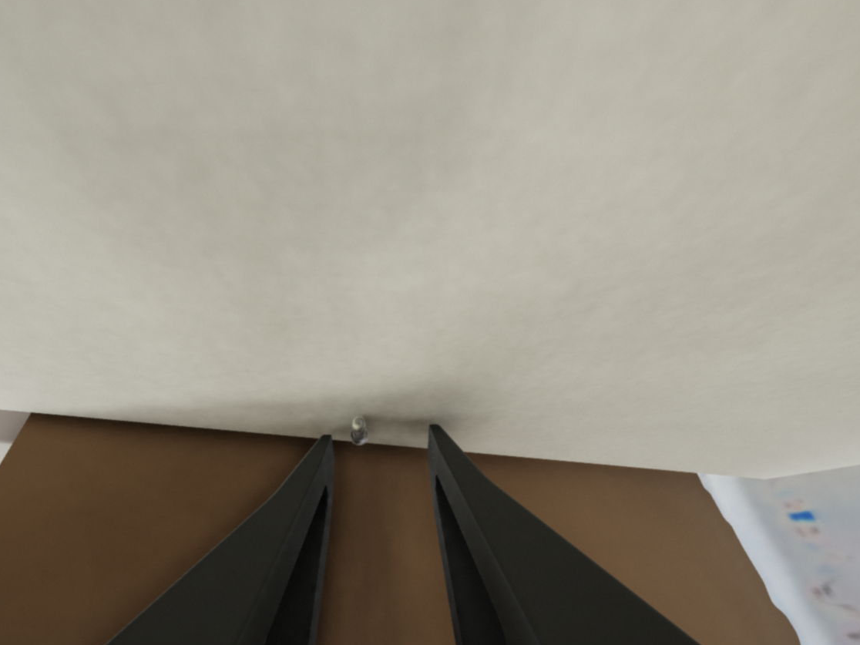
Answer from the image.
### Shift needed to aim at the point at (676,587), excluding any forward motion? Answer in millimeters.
right 159 millimetres, then down 123 millimetres

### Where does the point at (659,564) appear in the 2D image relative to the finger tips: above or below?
below

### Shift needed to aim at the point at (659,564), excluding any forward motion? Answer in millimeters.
right 153 millimetres, then down 116 millimetres

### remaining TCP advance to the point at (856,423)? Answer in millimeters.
roughly 14 millimetres

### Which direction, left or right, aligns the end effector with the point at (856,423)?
right

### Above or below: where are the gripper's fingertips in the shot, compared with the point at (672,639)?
above

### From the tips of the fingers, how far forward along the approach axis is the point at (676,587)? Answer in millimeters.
roughly 14 millimetres

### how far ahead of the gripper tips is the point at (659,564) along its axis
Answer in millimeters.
roughly 22 millimetres

